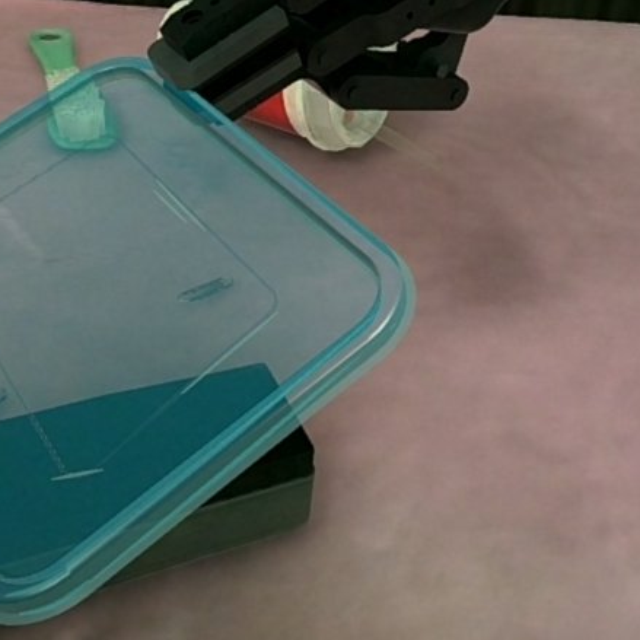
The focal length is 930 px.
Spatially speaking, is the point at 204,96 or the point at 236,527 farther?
the point at 236,527

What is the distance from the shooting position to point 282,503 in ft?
0.990

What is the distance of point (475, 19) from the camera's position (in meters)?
0.313

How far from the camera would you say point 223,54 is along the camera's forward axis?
26.4 cm

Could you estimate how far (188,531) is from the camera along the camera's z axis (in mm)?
292

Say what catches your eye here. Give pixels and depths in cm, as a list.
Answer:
- green brush (56, 66): 58.8 cm

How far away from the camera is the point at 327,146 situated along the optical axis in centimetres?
51.7

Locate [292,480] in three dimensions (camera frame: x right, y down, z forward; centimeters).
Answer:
(-0.9, 5.1, 29.8)

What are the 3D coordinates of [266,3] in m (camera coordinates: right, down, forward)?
(-0.015, -0.090, 0.268)

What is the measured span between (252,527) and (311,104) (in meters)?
0.260

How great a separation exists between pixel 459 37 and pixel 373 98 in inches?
1.74

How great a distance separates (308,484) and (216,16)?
14.6 centimetres

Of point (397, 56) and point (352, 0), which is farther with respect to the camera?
point (397, 56)

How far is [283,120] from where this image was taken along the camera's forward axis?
51.2cm

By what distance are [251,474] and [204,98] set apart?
0.114 m

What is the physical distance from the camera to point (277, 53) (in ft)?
0.911

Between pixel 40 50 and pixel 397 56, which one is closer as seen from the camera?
pixel 397 56

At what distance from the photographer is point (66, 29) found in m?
0.635
